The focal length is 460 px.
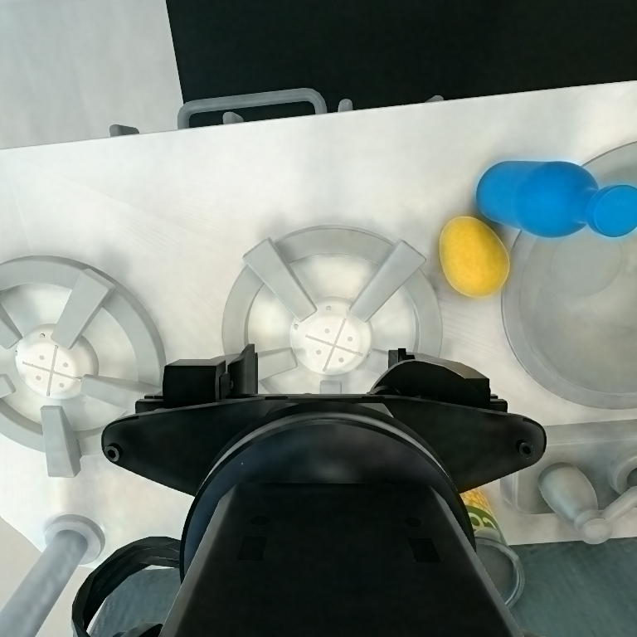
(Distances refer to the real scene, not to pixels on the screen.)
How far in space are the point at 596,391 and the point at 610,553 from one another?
0.400 feet

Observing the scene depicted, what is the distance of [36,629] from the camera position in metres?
0.27

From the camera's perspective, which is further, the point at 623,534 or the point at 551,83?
the point at 551,83

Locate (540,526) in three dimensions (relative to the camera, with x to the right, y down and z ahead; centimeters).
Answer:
(15.5, 14.5, 32.4)

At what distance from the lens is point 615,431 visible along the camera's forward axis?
0.949 ft

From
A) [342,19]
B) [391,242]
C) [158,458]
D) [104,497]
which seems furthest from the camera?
[342,19]

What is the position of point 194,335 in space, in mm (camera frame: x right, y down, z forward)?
(-75, 10, 282)

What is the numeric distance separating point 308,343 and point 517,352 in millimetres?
126

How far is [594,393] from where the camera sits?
288 mm

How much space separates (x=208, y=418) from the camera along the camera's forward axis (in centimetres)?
10.5

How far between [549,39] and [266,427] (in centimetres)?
79.4

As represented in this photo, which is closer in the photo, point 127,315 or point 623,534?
point 127,315

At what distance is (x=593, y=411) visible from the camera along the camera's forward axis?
295 mm

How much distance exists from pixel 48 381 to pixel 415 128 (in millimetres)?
255

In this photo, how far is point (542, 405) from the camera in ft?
0.96

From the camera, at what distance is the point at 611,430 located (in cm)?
29.1

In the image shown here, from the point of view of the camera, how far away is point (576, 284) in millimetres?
327

